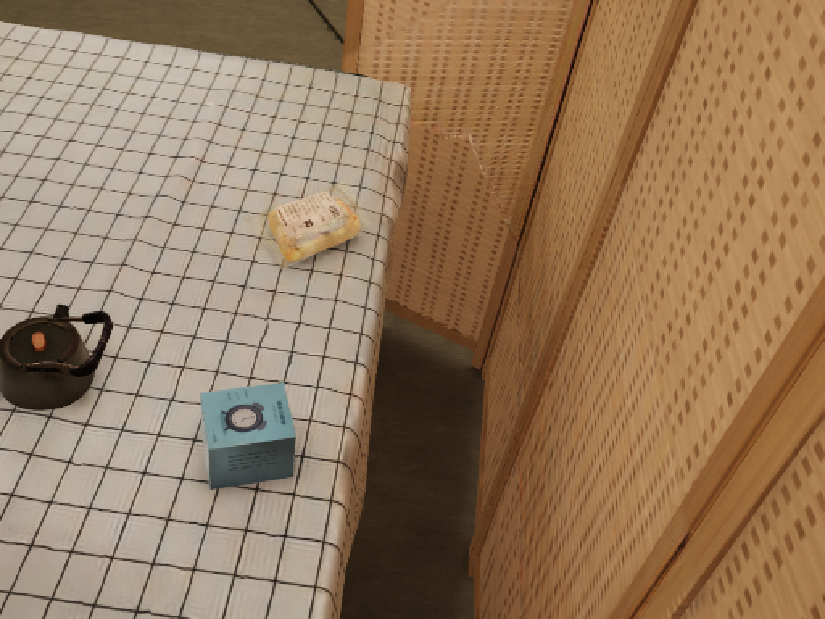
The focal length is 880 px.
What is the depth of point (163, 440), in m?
0.91
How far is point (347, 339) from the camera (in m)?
1.05
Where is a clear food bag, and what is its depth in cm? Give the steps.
Pixel: (335, 220)
Edges: (267, 242), (359, 201)
Span in pixels = √((359 - 267)² + (242 - 201)²) = 101 px
Actual span ≈ 13.6 cm
Depth = focal length × actual span / span in pixels = 880 × 13.6 / 101 = 118.5 cm
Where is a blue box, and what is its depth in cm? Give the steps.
Pixel: (242, 442)
Edges: (242, 387), (255, 483)
Span in pixels = √((255 - 242)² + (483 - 387)²) = 97 px
Actual span ≈ 9.8 cm
Depth = focal length × actual span / span in pixels = 880 × 9.8 / 97 = 88.9 cm
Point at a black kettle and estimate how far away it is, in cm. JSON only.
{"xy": [15, 382], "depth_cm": 89.5}
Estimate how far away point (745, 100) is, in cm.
69.9
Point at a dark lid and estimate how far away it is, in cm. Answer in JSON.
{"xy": [36, 348], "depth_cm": 90.2}
